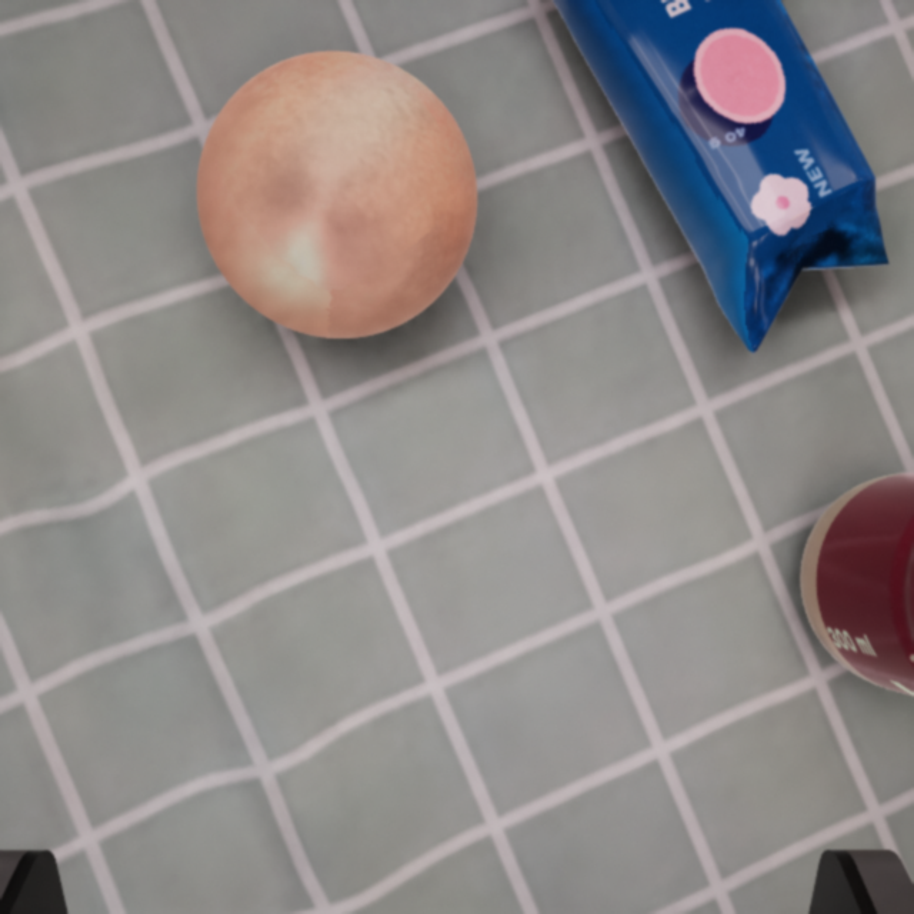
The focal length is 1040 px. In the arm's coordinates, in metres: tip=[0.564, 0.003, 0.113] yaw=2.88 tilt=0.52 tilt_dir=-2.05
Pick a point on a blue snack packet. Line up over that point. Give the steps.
Blue snack packet: pixel (697, 97)
Going straight down, the gripper lands at: (381, 680)
Error right in the picture ≈ 0.071 m
Error up in the picture ≈ 0.139 m
Picture right, in the arm's axes = (cos(yaw), sin(yaw)) = (cos(2.88), sin(2.88)) = (-0.966, 0.259)
Picture up, in the arm's axes = (-sin(yaw), cos(yaw)) = (-0.259, -0.966)
Move = error right · picture right + error up · picture up = 0.071 · (-0.966, 0.259) + 0.139 · (-0.259, -0.966) = (-0.105, -0.116) m
New position = tip + move = (0.564, 0.003) + (-0.105, -0.116) = (0.459, -0.113) m
Distance to move = √((-0.105)² + (-0.116)²) = 0.156 m
Lined up before moving (within 0.02 m)? 0.156 ≥ 0.02, so no
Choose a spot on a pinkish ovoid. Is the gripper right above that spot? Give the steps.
Pinkish ovoid: pixel (390, 203)
Going straight down, the gripper lands at: (381, 680)
Error right in the picture ≈ -0.001 m
Error up in the picture ≈ 0.103 m
Picture right, in the arm's axes = (cos(yaw), sin(yaw)) = (cos(2.88), sin(2.88)) = (-0.966, 0.259)
Picture up, in the arm's axes = (-sin(yaw), cos(yaw)) = (-0.259, -0.966)
Move = error right · picture right + error up · picture up = -0.001 · (-0.966, 0.259) + 0.103 · (-0.259, -0.966) = (-0.026, -0.100) m
New position = tip + move = (0.564, 0.003) + (-0.026, -0.100) = (0.538, -0.097) m
Distance to move = √((-0.026)² + (-0.100)²) = 0.103 m
Lined up (within 0.02 m)? 0.103 ≥ 0.02, so no
